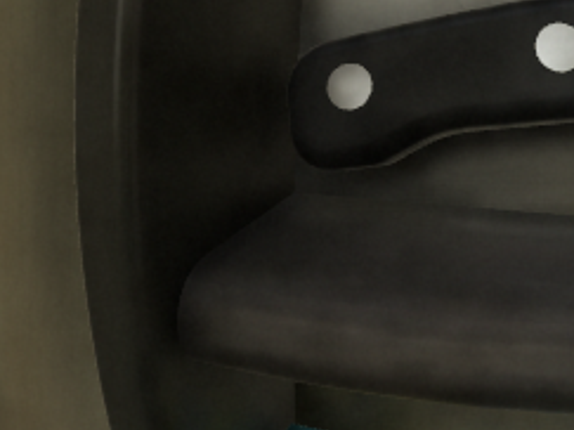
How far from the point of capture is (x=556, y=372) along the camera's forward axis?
56 mm

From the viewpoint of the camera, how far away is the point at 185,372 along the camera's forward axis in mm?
76

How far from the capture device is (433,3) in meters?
0.086

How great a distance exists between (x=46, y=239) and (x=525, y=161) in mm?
85

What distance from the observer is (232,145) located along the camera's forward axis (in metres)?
0.081

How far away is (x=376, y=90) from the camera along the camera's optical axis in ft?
0.254

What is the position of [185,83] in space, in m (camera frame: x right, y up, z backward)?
(-0.014, 0.017, -0.068)

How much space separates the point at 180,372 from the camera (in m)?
0.075

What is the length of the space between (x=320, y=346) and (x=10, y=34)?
6.3 centimetres

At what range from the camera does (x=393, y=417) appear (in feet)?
0.348

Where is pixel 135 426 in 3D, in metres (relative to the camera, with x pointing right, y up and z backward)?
(-0.023, -0.031, -0.071)

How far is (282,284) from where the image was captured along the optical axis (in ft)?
0.230

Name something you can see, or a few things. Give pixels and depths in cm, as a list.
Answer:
- knife (478, 72): 7.1 cm
